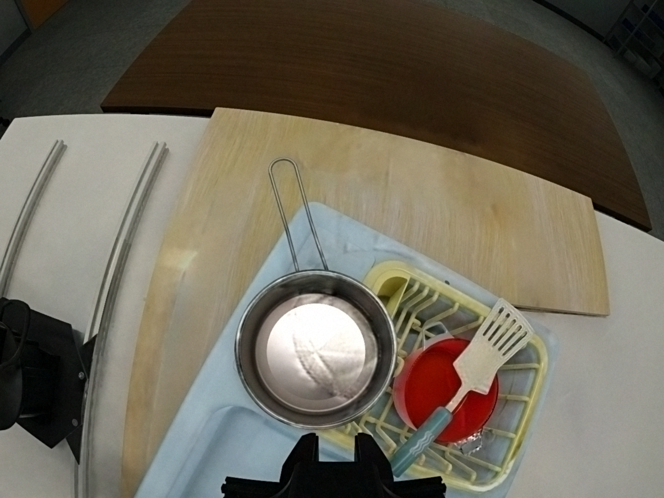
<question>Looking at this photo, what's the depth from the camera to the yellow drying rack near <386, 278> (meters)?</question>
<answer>It's roughly 0.234 m from the lens.</answer>
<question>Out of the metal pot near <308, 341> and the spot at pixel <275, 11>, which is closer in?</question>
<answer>The metal pot near <308, 341> is nearer the lens.</answer>
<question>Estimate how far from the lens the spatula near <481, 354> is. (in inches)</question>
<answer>Its depth is about 8.6 in.</answer>
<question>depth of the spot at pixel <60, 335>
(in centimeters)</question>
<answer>25.1 cm, roughly.</answer>
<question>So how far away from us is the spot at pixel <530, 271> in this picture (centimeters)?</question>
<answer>Somewhere near 35.4 cm.</answer>
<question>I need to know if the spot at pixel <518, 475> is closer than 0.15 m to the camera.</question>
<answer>No</answer>
